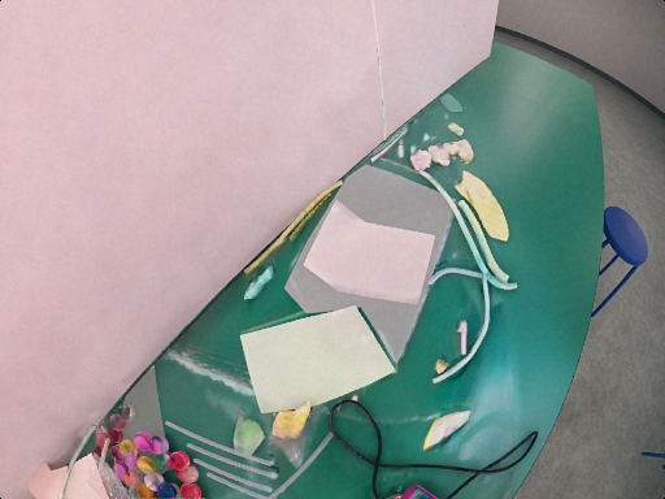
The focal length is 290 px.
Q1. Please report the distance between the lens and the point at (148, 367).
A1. around 41.0 cm

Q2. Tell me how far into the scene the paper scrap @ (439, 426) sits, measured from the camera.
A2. around 32.8 cm

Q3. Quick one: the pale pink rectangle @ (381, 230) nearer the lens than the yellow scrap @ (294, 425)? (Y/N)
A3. N

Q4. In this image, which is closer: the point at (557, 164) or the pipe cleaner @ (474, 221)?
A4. the pipe cleaner @ (474, 221)

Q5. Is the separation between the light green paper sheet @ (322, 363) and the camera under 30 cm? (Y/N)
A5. N

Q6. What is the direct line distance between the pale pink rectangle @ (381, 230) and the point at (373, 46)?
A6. around 35.6 cm

